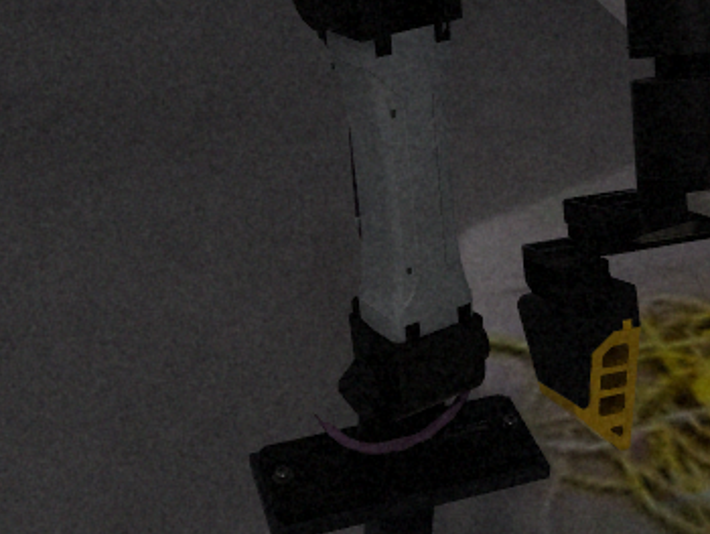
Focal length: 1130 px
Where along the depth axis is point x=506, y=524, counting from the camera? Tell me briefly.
Close to 1.38 meters.
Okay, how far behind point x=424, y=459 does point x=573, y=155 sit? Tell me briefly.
1.28 meters more distance.
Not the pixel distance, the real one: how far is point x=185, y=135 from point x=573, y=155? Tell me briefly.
Approximately 0.72 meters.
